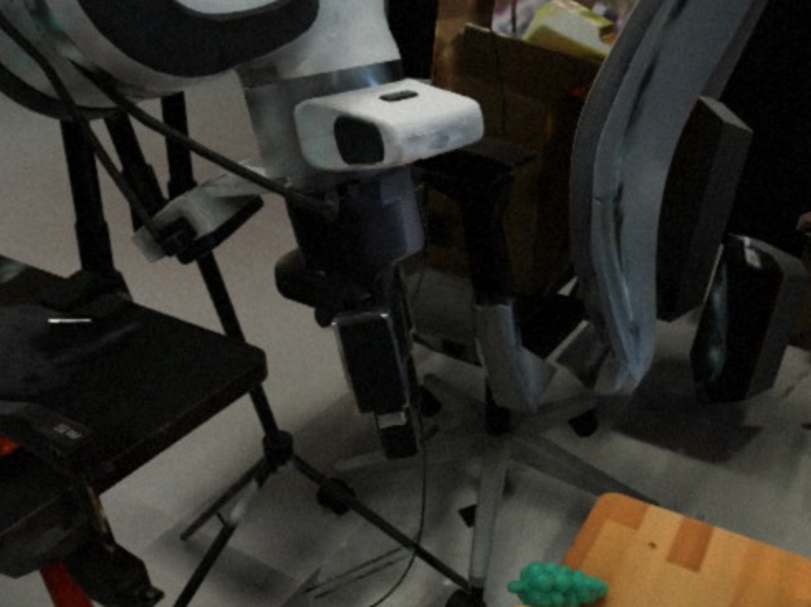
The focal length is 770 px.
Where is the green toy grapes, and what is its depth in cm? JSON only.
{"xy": [555, 587], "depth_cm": 58.7}
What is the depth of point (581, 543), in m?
0.675
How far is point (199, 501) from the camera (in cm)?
152.3
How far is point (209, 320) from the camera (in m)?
2.115
